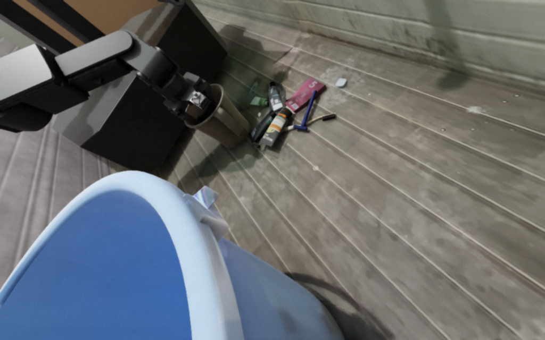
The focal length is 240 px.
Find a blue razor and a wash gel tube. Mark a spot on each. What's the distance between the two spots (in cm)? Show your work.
Blue razor: pixel (315, 92), depth ≈ 63.1 cm
Wash gel tube: pixel (274, 130), depth ≈ 63.0 cm
Difference across the image ≈ 14.5 cm
Depth difference = 63.1 - 63.0 = 0.1 cm
Total distance = sqrt(difference across the image^2 + depth difference^2) = sqrt(14.5^2 + 0.1^2) = 14.5 cm
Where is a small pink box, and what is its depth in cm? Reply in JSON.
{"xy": [297, 102], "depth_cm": 66.5}
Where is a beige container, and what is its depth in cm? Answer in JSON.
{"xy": [228, 120], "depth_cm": 62.7}
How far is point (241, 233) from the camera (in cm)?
59.0
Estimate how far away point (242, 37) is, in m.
1.021
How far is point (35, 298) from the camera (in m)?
0.301
